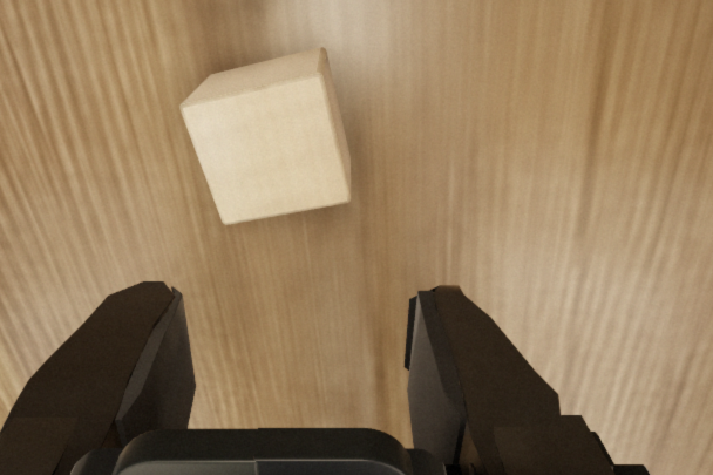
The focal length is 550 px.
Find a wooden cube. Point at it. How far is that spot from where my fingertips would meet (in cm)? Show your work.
Where the fingertips would meet: pixel (301, 334), depth ~ 11.3 cm
Wooden cube: pixel (243, 122), depth ~ 11.5 cm
Ahead = object depth - fingertip depth = 11.5 - 11.3 = 0.2 cm
Right of the fingertips ~ -1.2 cm
Down from the fingertips ~ -4.5 cm
Total distance = sqrt(ahead**2 + right**2 + down**2) = sqrt(0.2**2 + (-1.2)**2 + (-4.5)**2) = 4.7 cm
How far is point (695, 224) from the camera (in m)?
0.158
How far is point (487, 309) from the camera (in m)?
0.175
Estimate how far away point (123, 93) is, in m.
0.141
